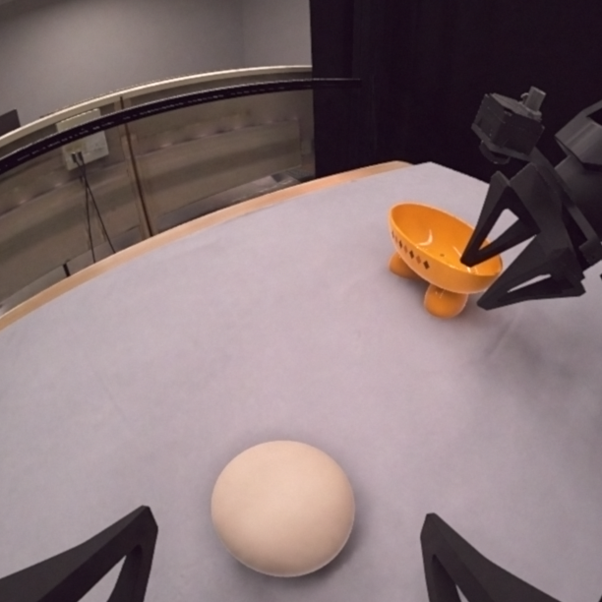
Q1. fingertips—the point at (160, 295) distance in inches? Digits only.
A1. 10.3

Q2. How far should you strafe to line up with the point at (582, 409) in inches?
A2. 8.5 to the right

Q3. In the gripper's frame of reference, is the point at (335, 576) up or down from the jaws' axis, and how much in inches?
A3. 2.5 down

Q4. Which direction, left or right, aligns the end effector with the point at (335, 576)?
A4. right

Q5. How far does the hand need to go straight ahead to be even with the point at (335, 576) in inches? Digits only.
A5. 0.7

Q6. Determine if the end effector, advanced 6 inches along its pointing direction, would still be short of the point at (582, 409).
A6. Nope

